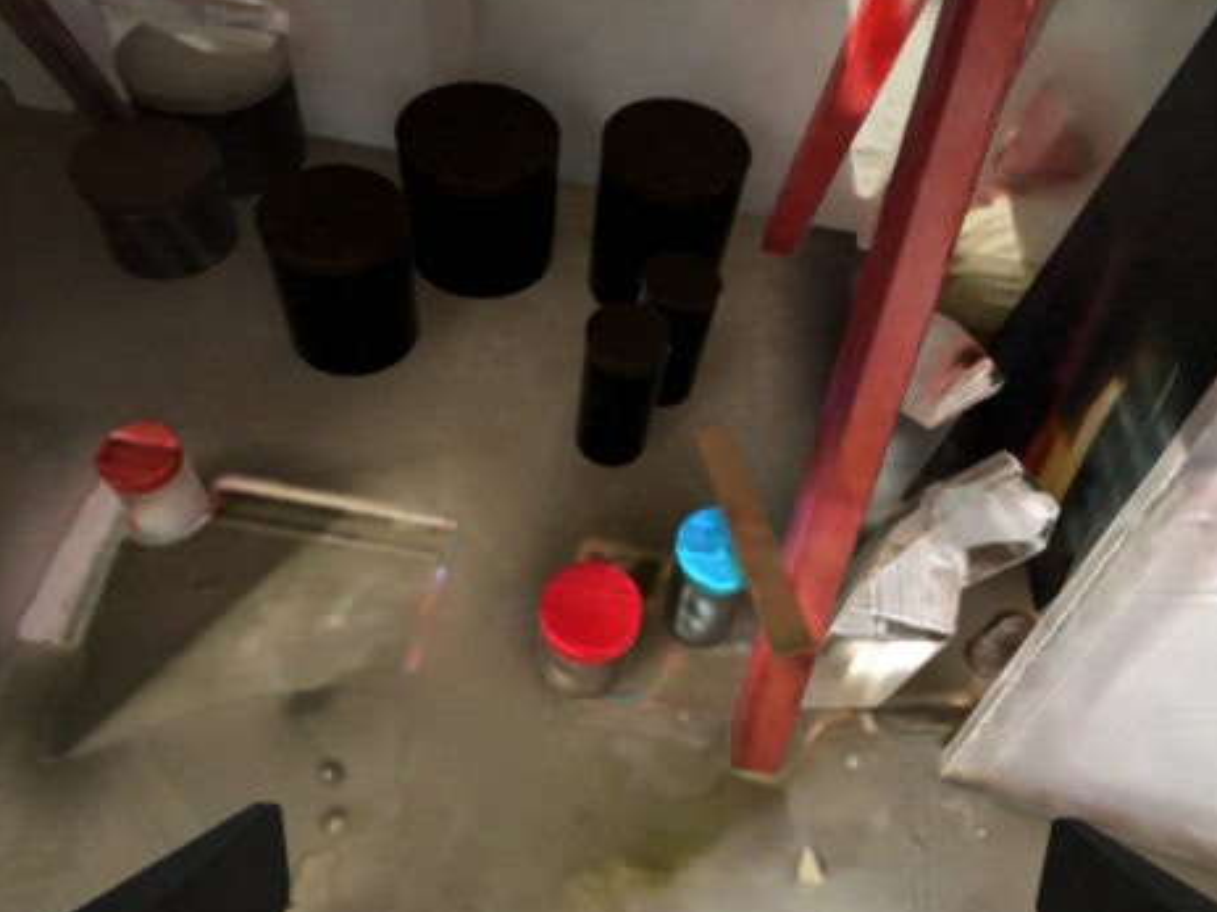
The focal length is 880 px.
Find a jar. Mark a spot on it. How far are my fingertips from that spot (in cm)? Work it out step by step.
Where the fingertips would meet: pixel (660, 856), depth ≈ 10.3 cm
Jar: pixel (130, 458), depth ≈ 84.8 cm
Forward = object depth - fingertip depth = 84.8 - 10.3 = 74.5 cm
Right of the fingertips ≈ -49.8 cm
Down from the fingertips ≈ -0.1 cm
Distance = sqrt(forward^2 + right^2 + down^2) = sqrt(74.5^2 + (-49.8)^2 + (-0.1)^2) = 89.6 cm
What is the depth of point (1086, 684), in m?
0.754
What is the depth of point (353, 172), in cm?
100.1
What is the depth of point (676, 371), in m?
1.047
